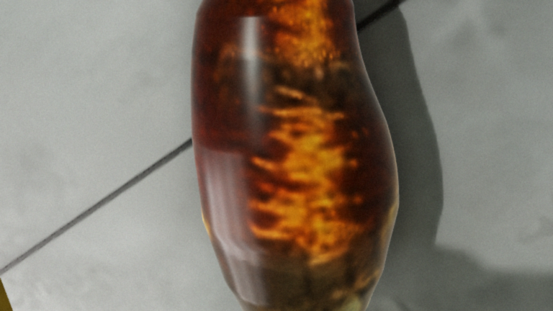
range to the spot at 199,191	0.118 m
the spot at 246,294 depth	0.116 m
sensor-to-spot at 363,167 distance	0.106 m
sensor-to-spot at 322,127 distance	0.101 m
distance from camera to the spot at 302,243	0.105 m
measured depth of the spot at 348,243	0.107 m
